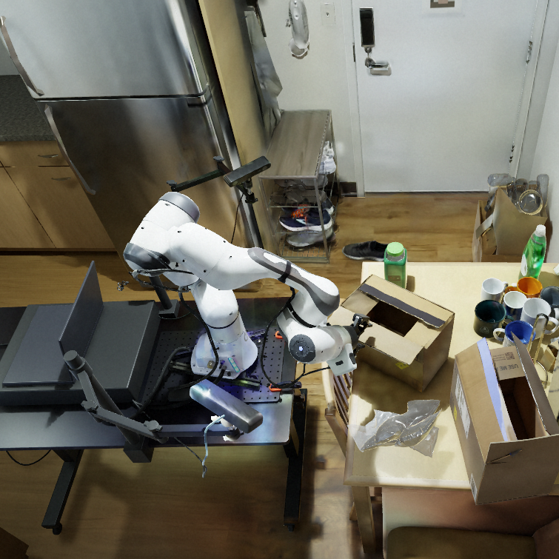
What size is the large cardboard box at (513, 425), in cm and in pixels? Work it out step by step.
Physical size ≈ 41.7 cm
Endpoints: (494, 348), (531, 497)
Apparent size = √((531 − 494)² + (497 − 348)²) = 154 px
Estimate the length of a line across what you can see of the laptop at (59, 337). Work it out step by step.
Physical size ≈ 42.7 cm
Endpoints: (37, 384), (95, 265)
Apparent size = √((95 − 37)² + (384 − 265)²) = 132 px
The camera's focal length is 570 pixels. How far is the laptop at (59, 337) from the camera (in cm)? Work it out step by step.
Distance = focal length × physical size ÷ apparent size = 570 × 42.7 ÷ 132 = 184.4 cm
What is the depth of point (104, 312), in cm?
202.9
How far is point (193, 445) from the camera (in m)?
1.768
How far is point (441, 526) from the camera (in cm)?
185.5
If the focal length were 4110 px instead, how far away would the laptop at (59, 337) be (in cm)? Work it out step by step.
Distance = focal length × physical size ÷ apparent size = 4110 × 42.7 ÷ 132 = 1329.5 cm
